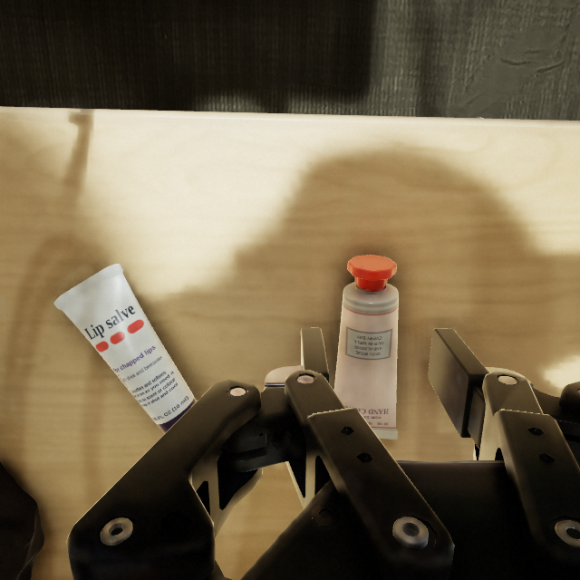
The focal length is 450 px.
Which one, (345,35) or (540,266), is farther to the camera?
(345,35)

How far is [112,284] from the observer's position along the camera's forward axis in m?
0.172

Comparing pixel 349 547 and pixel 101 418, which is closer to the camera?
pixel 349 547

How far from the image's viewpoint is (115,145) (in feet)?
0.528

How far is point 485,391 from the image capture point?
0.122 metres

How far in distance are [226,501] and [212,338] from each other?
0.269 feet

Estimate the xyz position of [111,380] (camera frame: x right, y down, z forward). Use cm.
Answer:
(-7.5, 3.8, 19.1)

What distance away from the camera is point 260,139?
160mm

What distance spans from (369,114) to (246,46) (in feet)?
0.848

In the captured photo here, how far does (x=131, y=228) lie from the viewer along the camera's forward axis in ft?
0.559

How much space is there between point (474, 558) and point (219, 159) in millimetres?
138

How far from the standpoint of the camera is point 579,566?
0.065 meters

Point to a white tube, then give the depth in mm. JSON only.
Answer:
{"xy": [108, 298], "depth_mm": 172}

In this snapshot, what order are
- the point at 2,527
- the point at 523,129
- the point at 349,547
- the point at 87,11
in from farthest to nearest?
the point at 87,11
the point at 2,527
the point at 523,129
the point at 349,547

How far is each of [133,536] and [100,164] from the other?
130 mm

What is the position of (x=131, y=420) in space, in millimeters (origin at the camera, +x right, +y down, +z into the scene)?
(-69, 57, 198)

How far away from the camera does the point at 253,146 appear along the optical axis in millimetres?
161

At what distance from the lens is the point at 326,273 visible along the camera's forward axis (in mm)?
176
